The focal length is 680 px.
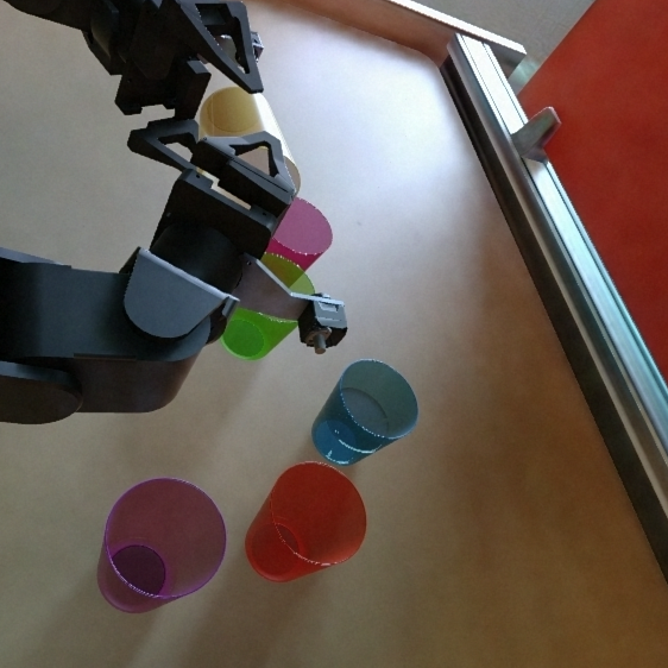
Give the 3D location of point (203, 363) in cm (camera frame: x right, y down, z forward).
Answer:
(-11.9, 2.6, 62.0)

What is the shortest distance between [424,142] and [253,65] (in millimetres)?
566

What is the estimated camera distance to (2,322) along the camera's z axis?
330 mm

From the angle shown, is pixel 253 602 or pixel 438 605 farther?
pixel 438 605

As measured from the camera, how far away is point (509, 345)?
2.765 feet

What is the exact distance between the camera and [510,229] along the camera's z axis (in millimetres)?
1042

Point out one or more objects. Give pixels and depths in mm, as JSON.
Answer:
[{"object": "red plastic cup", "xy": [323, 510], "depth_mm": 544}, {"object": "blue plastic cup", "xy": [360, 429], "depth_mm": 555}, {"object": "purple plastic cup", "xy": [142, 544], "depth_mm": 504}]

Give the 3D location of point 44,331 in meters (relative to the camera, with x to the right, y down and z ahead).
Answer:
(-0.140, -0.002, 0.331)

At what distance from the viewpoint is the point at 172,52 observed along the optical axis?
521 mm

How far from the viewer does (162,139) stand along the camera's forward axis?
1.892ft

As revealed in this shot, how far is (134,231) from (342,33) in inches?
24.41

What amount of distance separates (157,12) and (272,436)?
356mm

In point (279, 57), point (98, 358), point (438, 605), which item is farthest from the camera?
point (279, 57)

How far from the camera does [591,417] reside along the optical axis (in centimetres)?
83.7

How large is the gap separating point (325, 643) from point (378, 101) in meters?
0.786

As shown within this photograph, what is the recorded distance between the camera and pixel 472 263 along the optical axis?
90.6cm

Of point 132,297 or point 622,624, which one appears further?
point 622,624

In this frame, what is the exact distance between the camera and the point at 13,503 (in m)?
0.482
